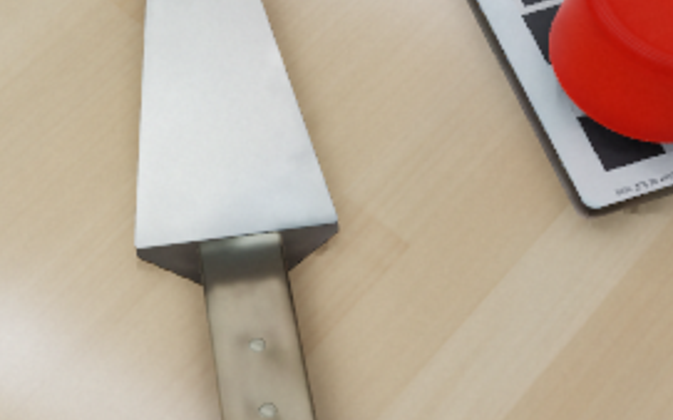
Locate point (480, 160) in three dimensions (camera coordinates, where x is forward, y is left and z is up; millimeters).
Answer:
(372, -43, 15)

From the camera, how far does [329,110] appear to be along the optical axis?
376 millimetres

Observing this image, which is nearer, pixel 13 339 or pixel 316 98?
pixel 13 339

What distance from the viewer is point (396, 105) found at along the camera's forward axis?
14.91 inches

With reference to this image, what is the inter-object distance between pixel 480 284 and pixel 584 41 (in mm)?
75

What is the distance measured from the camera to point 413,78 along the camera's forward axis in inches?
15.11

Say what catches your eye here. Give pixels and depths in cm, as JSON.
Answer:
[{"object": "metal spatula", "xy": [244, 123], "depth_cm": 36.3}]

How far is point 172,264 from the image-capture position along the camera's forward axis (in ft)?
1.133

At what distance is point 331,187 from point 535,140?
0.065 m

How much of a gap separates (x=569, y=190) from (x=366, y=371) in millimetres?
84

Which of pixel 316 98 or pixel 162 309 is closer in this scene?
pixel 162 309

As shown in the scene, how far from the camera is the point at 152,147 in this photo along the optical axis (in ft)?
1.173

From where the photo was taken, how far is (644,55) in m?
0.338

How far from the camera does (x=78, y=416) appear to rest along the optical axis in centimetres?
32.5

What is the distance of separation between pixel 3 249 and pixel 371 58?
0.131 m

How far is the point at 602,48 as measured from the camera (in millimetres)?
346

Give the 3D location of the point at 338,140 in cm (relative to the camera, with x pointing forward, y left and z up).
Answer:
(37.2, 0.0, 2.1)
